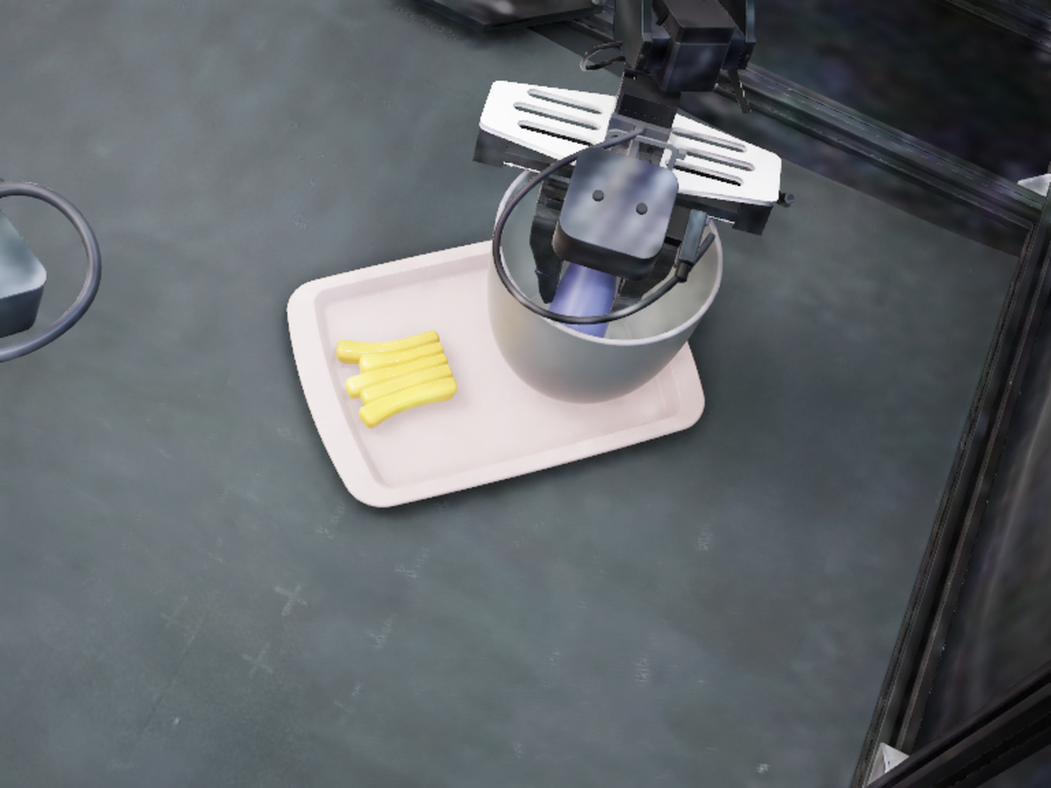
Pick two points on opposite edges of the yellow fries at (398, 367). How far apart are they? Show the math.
True size ≈ 6.1 cm
Edges: (345, 388), (444, 351)
Apparent size = √((444 − 345)² + (388 − 351)²) = 106 px
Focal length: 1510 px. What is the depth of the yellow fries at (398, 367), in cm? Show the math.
Distance = focal length × true size / apparent size = 1510 × 6.1 / 106 = 86.9 cm
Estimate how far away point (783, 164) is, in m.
0.98
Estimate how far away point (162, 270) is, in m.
0.87
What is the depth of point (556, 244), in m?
0.67
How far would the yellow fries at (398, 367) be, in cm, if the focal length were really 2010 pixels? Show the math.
Distance = focal length × true size / apparent size = 2010 × 6.1 / 106 = 115.7 cm
